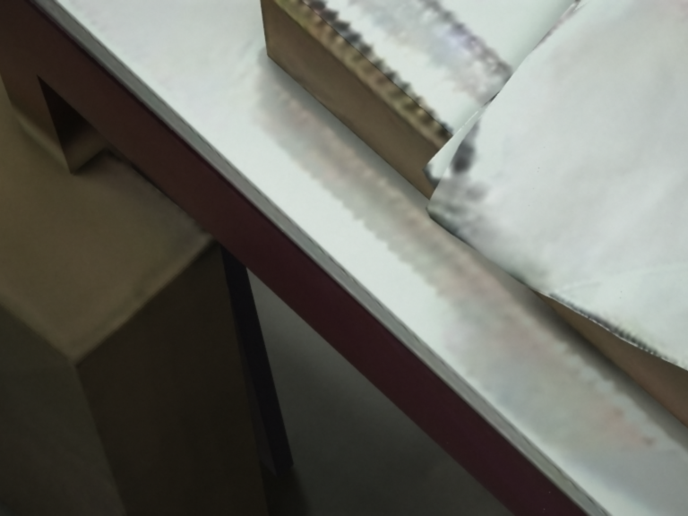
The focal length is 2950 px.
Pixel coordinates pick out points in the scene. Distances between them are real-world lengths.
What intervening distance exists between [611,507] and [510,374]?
0.288 ft

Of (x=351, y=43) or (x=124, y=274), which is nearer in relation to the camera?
(x=351, y=43)

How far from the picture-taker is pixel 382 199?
155.2cm

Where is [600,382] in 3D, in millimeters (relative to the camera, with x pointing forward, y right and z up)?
(1500, 131, -64)

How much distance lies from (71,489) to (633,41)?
0.762m

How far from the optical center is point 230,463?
211.7cm

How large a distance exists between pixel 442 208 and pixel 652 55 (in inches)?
5.16

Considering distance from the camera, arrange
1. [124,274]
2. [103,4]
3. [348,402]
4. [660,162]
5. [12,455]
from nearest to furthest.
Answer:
[660,162], [103,4], [124,274], [12,455], [348,402]

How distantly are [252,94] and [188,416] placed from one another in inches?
18.47

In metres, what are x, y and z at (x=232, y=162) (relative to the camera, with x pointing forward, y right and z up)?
(1.567, -0.059, 0.051)

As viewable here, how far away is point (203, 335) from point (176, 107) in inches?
14.95

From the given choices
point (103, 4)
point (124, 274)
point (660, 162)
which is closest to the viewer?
point (660, 162)

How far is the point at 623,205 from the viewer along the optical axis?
4.712 feet

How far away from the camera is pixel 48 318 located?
1.846m

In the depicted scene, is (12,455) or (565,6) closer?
(565,6)

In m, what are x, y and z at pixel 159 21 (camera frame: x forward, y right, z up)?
(1.605, -0.101, 0.129)

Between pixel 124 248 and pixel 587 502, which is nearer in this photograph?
pixel 587 502

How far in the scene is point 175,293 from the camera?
186.6 cm

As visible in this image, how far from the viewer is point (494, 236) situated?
143.8 centimetres

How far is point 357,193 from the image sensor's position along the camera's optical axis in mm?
1554

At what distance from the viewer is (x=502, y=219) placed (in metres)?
1.440

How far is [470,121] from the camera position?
1.470m

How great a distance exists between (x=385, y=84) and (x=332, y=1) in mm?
55
